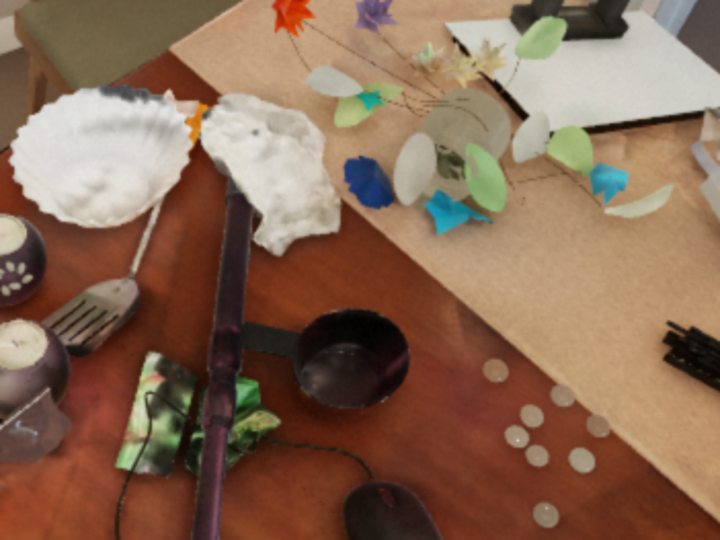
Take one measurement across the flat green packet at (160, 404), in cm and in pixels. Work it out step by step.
Physical size ≈ 8.7 cm
Endpoints: (142, 471), (173, 361)
Apparent size = √((173 − 142)² + (471 − 361)²) = 114 px
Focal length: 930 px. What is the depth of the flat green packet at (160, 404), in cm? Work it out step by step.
Depth = focal length × physical size / apparent size = 930 × 8.7 / 114 = 71.0 cm
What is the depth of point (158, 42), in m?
1.499
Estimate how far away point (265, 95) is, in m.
0.945
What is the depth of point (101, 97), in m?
0.828
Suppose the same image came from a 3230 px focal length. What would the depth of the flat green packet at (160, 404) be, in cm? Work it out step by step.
Depth = focal length × physical size / apparent size = 3230 × 8.7 / 114 = 246.5 cm
